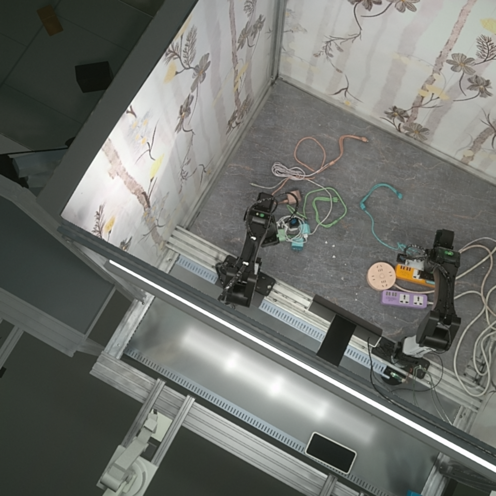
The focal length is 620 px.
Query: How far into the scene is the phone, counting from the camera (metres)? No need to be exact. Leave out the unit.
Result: 2.1
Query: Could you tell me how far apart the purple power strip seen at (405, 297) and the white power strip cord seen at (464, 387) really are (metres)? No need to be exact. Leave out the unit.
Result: 0.4
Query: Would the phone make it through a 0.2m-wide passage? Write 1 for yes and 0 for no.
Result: 1
